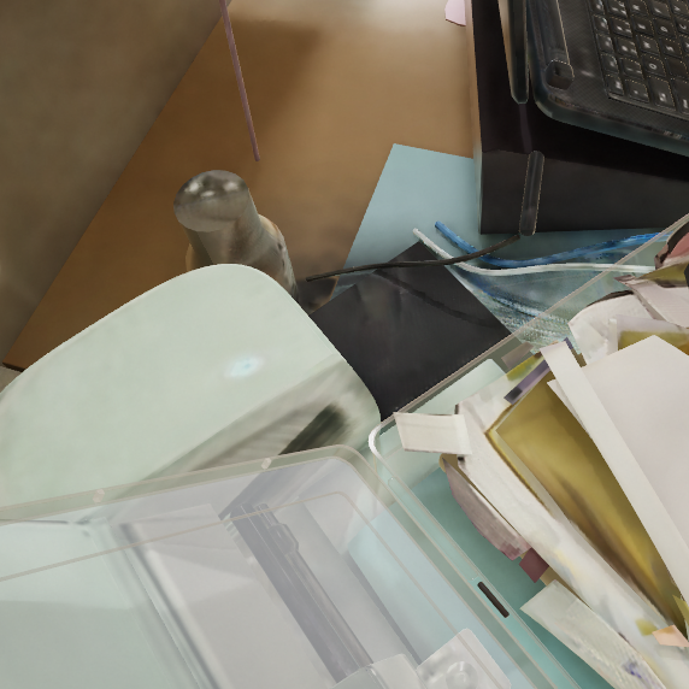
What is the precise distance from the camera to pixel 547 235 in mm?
547

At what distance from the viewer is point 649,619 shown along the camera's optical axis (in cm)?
31.7

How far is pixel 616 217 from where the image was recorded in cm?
53.2

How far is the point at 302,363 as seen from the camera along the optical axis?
32.7 centimetres

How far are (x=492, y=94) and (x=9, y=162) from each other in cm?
32.0

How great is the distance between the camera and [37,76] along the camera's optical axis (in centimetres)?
52.0

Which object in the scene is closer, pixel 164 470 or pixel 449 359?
pixel 164 470

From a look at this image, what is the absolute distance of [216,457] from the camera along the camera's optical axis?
1.083 feet

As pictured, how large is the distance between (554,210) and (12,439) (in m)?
0.37

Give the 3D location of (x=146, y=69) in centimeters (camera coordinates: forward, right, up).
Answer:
(63.1, -16.0, 22.2)

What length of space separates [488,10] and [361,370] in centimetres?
28.8

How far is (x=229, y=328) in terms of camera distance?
1.118ft

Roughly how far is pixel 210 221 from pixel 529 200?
182 millimetres

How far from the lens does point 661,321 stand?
39.0cm

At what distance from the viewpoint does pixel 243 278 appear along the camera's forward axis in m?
0.35

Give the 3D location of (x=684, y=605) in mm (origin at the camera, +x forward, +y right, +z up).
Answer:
(315, 140, -108)

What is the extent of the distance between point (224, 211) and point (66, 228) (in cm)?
19.9

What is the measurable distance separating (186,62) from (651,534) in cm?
55.7

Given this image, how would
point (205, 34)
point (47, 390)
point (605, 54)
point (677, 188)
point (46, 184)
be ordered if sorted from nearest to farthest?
1. point (47, 390)
2. point (605, 54)
3. point (677, 188)
4. point (46, 184)
5. point (205, 34)

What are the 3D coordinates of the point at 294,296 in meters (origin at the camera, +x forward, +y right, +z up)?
(0.530, -0.034, 0.032)

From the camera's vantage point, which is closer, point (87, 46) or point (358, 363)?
point (358, 363)

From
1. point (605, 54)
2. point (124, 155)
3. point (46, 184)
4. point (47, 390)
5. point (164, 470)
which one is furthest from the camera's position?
point (124, 155)
